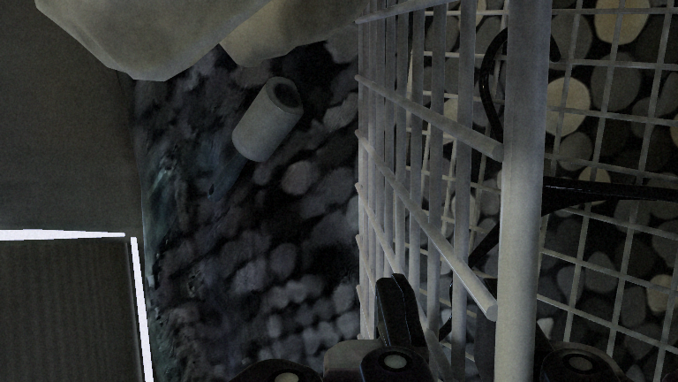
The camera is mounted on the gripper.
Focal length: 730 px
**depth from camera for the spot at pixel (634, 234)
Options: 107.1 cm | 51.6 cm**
51.6 cm

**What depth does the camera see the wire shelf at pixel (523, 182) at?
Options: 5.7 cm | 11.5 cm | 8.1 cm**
11.5 cm

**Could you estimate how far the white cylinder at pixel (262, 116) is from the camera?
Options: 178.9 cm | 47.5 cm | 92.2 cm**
92.2 cm

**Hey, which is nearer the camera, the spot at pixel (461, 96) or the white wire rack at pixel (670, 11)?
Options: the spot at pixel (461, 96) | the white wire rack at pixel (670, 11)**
the spot at pixel (461, 96)

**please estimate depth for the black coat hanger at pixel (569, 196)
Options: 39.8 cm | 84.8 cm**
39.8 cm

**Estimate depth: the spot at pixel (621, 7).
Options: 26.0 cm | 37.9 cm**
37.9 cm

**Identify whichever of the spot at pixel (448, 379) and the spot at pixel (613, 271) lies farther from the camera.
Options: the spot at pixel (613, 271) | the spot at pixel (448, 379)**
the spot at pixel (613, 271)

